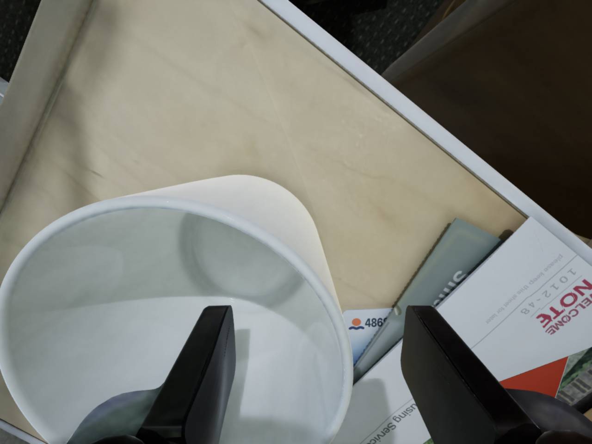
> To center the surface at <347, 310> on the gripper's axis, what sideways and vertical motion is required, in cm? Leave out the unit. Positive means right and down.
(2.5, 4.6)
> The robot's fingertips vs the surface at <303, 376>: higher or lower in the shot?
Higher.
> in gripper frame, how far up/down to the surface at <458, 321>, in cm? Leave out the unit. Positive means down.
4.5
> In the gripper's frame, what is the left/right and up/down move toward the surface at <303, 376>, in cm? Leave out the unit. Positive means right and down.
(-0.4, 3.0)
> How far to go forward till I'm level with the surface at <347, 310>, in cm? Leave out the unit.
8.4
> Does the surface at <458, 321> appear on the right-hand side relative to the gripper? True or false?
True.
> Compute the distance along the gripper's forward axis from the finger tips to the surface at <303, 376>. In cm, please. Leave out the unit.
1.4
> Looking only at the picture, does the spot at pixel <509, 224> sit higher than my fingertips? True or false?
True.
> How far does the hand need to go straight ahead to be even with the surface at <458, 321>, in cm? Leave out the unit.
7.1
